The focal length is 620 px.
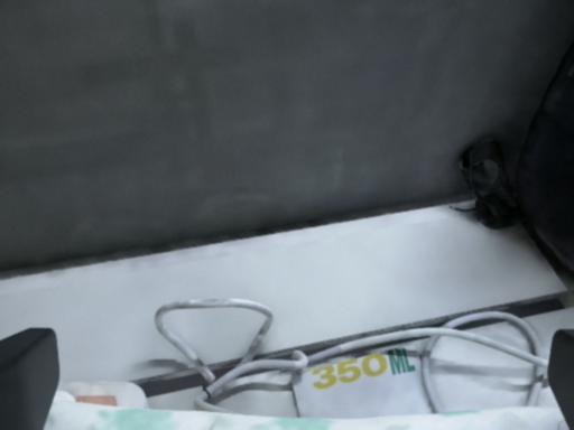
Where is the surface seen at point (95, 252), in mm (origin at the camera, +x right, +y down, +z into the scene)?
(-210, 41, 682)

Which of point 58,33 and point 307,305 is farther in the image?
point 307,305

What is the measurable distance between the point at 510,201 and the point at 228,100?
356 mm

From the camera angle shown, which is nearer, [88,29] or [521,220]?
[88,29]

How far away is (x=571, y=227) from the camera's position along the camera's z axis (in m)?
0.643

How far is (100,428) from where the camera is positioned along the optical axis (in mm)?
119

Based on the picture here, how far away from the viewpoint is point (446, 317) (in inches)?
24.88

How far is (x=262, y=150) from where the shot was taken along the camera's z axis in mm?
635

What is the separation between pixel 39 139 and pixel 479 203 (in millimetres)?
488

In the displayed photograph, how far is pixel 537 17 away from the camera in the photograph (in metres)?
0.599

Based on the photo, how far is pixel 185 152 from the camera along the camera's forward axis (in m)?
0.612

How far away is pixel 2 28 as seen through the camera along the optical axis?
18.80 inches

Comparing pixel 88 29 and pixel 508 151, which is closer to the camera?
pixel 88 29

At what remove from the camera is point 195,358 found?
566 millimetres

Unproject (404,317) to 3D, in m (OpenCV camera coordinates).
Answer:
(0.119, 0.104, 0.627)

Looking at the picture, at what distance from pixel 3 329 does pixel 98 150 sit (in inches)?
7.89

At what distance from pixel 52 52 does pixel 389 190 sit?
40.0cm
